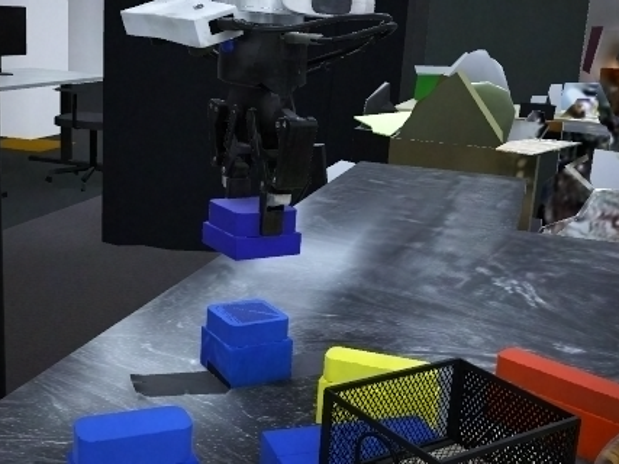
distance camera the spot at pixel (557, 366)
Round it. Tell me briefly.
The depth is 73cm.
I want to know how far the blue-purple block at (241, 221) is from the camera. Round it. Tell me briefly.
It's roughly 72cm from the lens.
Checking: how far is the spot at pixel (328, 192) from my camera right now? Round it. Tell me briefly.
It's 165cm away.
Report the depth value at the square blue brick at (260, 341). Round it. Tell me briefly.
79cm or so.
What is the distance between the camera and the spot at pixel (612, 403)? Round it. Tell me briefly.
About 67cm from the camera.
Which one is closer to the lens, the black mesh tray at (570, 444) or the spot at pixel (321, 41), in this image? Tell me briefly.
That would be the black mesh tray at (570, 444).
